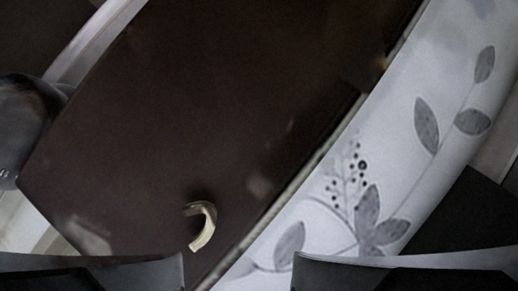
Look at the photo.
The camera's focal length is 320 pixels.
**What is the two-direction offset between the gripper axis and the surface at (166, 185)?**
left: 1.3 inches / up: 0.5 inches

**my fingertips and the surface at (500, 201): how far apart?**
5.0 inches

**Camera-to-surface at (166, 185) range?**
6.0 inches

